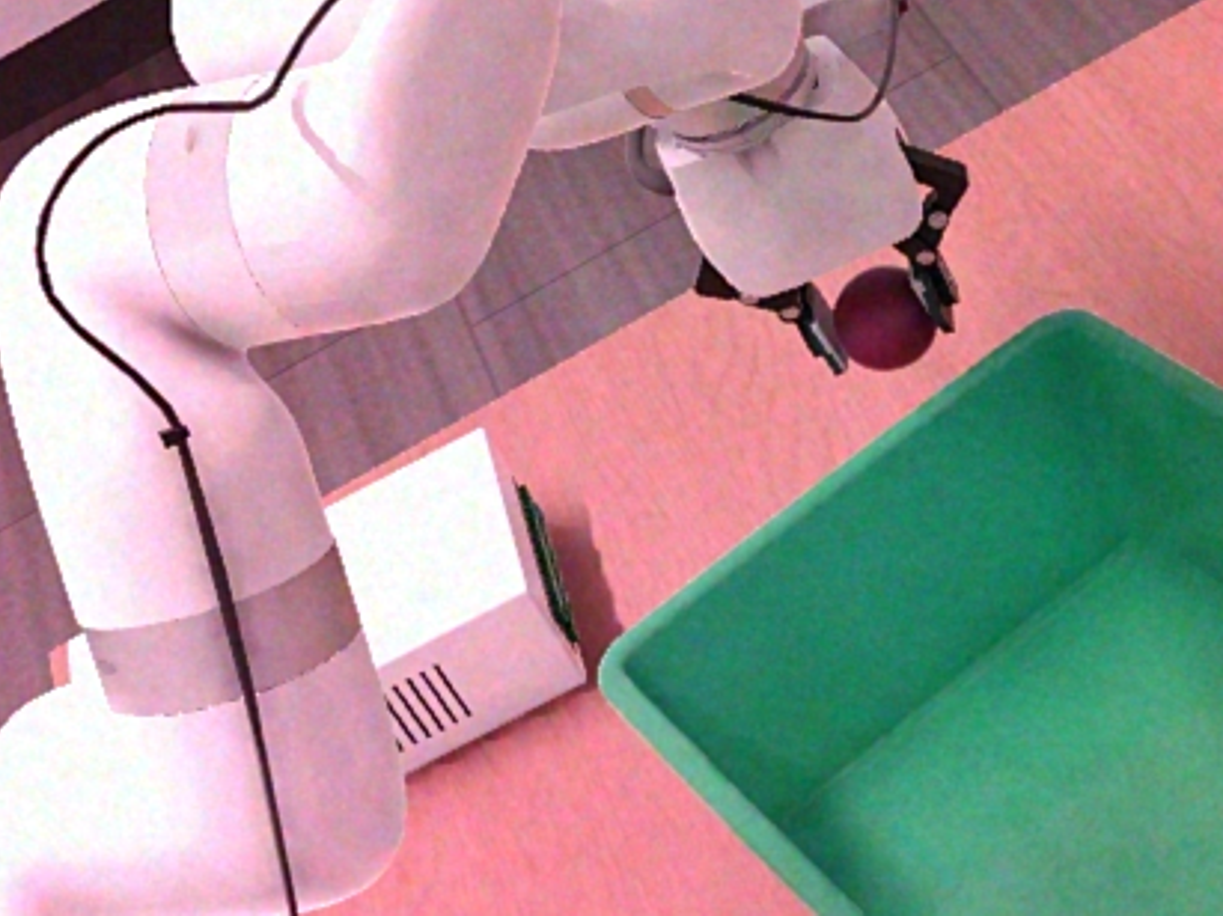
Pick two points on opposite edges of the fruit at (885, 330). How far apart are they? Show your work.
True size ≈ 5.2 cm
Opposite edges: (857, 276), (905, 368)
Apparent size = √((905 - 857)² + (368 - 276)²) = 104 px
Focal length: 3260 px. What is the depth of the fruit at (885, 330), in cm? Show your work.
Depth = focal length × true size / apparent size = 3260 × 5.2 / 104 = 163.0 cm
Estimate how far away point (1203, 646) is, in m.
1.53
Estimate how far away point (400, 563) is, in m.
1.74
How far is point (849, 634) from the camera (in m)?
1.56
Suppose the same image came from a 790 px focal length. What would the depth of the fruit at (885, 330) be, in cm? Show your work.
Depth = focal length × true size / apparent size = 790 × 5.2 / 104 = 39.5 cm
